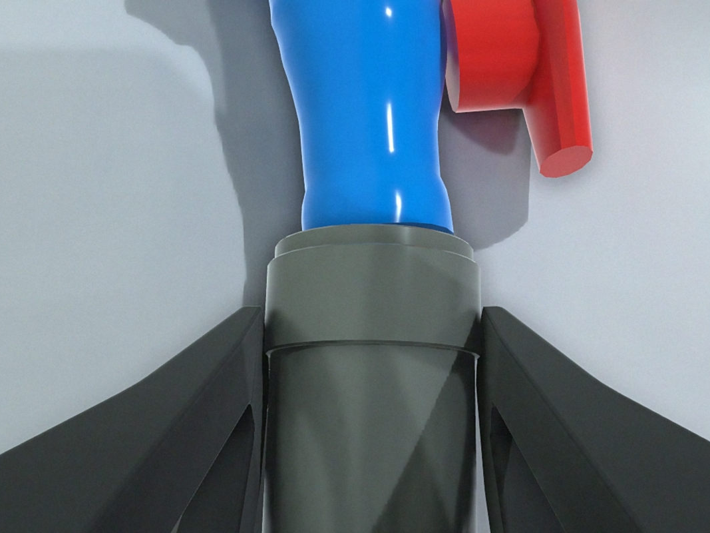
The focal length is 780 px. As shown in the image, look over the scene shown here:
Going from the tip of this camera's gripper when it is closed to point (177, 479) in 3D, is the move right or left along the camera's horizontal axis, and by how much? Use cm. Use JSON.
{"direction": "left", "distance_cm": 1.8}

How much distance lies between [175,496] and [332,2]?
0.076m

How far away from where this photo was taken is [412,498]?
0.318 ft

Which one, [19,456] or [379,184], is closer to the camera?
[19,456]

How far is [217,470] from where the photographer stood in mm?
100

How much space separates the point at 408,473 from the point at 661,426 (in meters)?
0.039

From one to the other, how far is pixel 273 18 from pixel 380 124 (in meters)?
0.028

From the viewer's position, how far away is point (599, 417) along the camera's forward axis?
6.9 centimetres

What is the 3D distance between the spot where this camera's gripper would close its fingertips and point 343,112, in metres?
0.034

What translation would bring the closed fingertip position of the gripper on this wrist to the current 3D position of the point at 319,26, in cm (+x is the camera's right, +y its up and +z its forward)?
(-0.8, 4.7, 0.2)

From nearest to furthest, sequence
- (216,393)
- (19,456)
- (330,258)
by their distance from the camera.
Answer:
1. (19,456)
2. (216,393)
3. (330,258)

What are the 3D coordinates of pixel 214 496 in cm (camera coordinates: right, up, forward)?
(-1.7, -2.9, 9.8)

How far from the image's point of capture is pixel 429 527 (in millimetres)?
97

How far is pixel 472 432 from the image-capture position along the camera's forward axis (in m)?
0.107

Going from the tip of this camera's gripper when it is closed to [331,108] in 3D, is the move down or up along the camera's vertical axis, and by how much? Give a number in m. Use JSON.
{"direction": "up", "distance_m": 0.034}

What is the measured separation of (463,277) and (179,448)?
0.050 meters

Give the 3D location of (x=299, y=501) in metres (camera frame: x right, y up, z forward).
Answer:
(-0.007, -0.030, 0.099)

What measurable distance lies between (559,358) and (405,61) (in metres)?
0.053

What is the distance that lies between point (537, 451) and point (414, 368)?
0.027 m

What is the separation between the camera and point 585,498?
6.2 centimetres

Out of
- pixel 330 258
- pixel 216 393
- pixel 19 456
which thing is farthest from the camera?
pixel 330 258

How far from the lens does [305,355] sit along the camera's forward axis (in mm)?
103

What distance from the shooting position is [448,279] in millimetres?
105

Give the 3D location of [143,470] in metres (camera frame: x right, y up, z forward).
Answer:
(-0.016, -0.016, 0.061)

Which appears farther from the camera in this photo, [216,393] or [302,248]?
[302,248]

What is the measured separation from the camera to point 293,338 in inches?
4.10

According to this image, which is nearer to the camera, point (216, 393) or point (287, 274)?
point (216, 393)
